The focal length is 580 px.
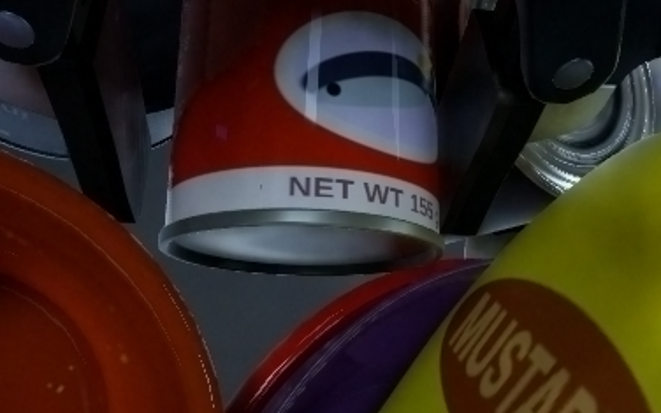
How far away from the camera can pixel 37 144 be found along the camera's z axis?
0.144m

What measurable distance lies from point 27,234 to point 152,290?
0.76 inches

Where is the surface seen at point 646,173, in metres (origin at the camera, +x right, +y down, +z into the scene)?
(0.049, -0.005, 0.089)

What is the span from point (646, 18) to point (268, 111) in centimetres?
5.5

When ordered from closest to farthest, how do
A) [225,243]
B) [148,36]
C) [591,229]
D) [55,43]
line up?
[55,43], [591,229], [225,243], [148,36]

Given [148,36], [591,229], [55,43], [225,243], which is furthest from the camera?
[148,36]

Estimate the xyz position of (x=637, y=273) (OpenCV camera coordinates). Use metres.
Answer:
(0.044, 0.010, 0.081)

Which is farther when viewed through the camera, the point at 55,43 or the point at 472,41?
the point at 472,41

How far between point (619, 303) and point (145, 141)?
0.088 metres

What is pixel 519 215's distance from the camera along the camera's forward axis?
0.140 metres

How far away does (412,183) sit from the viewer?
0.319 feet

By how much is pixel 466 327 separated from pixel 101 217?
7.0 cm

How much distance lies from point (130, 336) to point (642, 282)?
0.074 m

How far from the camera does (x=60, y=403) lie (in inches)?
5.35

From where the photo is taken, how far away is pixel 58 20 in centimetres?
6.9

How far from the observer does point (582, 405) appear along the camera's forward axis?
8.0 centimetres

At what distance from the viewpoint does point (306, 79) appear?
0.307 feet

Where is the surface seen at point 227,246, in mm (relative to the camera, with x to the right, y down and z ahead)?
(-21, 8, 117)

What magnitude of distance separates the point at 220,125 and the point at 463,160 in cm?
4.1

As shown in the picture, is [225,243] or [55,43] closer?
[55,43]

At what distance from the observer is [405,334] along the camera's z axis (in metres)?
0.152

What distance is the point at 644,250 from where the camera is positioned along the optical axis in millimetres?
81

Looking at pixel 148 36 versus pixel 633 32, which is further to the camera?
pixel 148 36
